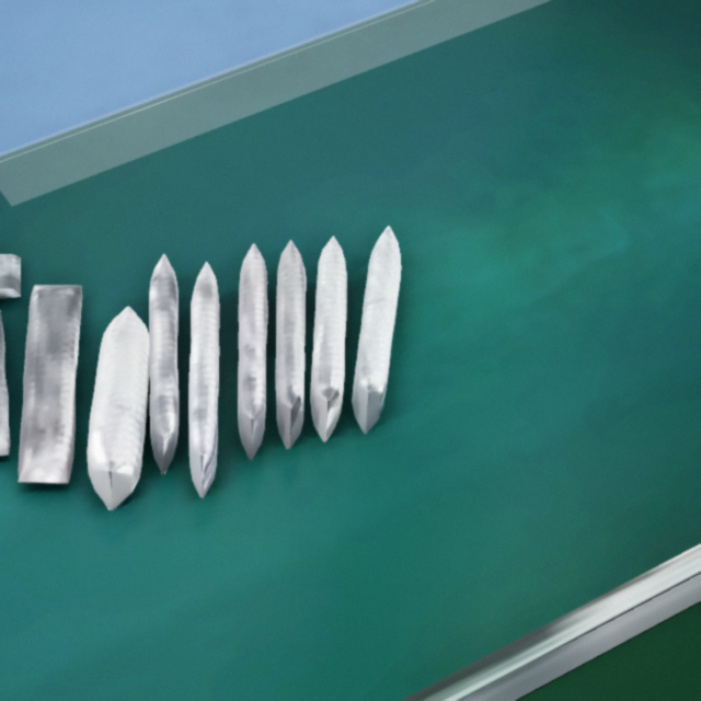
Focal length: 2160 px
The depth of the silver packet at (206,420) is 81.8 centimetres.
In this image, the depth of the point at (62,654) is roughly 77.7 centimetres.
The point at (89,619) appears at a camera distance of 78.7 centimetres.
